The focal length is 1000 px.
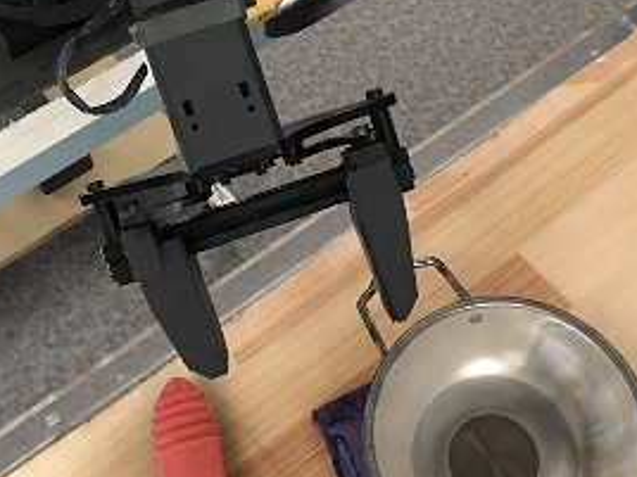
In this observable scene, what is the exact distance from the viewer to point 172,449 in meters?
0.350

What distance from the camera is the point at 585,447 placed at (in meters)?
0.355

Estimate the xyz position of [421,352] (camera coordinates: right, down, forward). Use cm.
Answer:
(3.6, 4.0, 35.7)

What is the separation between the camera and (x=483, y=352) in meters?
0.368

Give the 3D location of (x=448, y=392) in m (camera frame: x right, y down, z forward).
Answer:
(0.047, 0.055, 0.366)

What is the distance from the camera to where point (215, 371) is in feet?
1.024

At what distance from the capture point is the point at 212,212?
0.311 m

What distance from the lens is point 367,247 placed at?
11.97 inches

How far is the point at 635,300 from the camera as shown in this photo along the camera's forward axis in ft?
1.305

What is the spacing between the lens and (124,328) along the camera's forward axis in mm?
1048

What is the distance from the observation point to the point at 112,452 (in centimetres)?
36.7

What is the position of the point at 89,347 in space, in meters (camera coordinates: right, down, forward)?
(-0.235, 0.111, 1.037)
